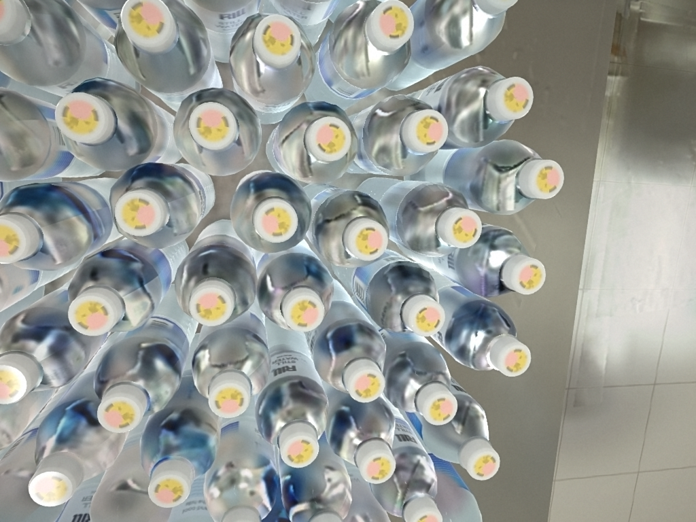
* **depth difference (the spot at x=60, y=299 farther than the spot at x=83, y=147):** 6.5cm
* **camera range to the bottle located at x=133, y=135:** 31.0cm
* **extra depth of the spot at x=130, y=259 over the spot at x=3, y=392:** 4.6cm
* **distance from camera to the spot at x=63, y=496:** 31.1cm
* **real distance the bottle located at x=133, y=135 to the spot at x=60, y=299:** 15.0cm
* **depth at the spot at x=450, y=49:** 36.3cm
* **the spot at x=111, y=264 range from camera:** 32.7cm
